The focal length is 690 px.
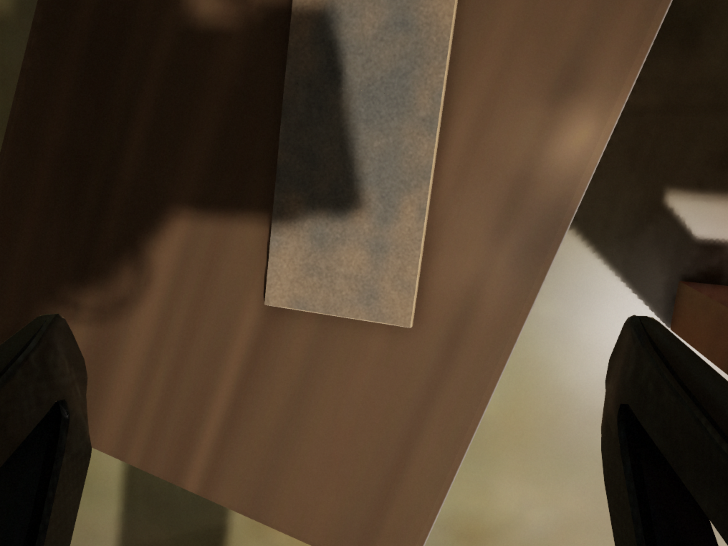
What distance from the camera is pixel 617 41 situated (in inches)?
9.98

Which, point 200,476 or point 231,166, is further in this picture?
point 200,476

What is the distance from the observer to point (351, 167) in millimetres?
273

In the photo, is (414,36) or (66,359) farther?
(414,36)

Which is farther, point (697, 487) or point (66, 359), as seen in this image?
point (66, 359)

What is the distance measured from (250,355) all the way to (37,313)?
10.1cm

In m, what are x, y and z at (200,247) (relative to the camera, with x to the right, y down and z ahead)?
(-0.070, -0.011, 0.294)

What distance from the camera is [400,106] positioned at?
0.266 metres

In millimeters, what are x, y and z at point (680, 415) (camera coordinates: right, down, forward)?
(36, 16, 79)

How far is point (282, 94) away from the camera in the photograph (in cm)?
27.6

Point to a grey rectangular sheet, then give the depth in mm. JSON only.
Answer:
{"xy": [380, 170], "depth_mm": 271}

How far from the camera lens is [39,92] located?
0.960 ft

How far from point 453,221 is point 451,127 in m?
0.037

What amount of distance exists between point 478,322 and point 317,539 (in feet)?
0.410

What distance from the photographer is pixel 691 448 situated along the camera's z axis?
76 mm

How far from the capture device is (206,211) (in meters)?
0.290

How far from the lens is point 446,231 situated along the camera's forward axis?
0.276 meters

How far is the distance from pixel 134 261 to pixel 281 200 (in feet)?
0.244
